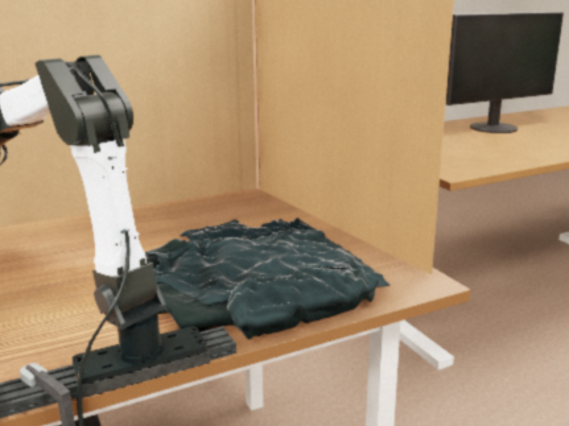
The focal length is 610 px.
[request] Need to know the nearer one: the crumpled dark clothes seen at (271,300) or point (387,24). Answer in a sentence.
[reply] Of the crumpled dark clothes seen at (271,300) and point (387,24), nearest the camera position is the crumpled dark clothes seen at (271,300).
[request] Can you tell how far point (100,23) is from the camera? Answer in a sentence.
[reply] Point (100,23) has a depth from the camera of 1.52 metres.
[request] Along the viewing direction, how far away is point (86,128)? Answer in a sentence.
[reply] The estimated depth of point (86,128) from the camera is 0.84 metres.
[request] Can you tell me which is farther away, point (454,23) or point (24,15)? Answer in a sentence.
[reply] Ranking point (454,23) and point (24,15) by depth, the farther comes out as point (454,23).
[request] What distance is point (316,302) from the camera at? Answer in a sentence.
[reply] Measured from the camera, point (316,302) is 1.08 metres away.
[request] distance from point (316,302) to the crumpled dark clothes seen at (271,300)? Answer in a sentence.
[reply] A string stretched from point (316,302) to the crumpled dark clothes seen at (271,300) would measure 0.08 metres.
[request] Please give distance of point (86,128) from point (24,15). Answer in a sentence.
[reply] The actual distance between point (86,128) and point (24,15) is close to 0.78 metres.
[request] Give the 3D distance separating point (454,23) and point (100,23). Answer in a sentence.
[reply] distance from point (454,23) to point (100,23) is roughly 1.39 metres
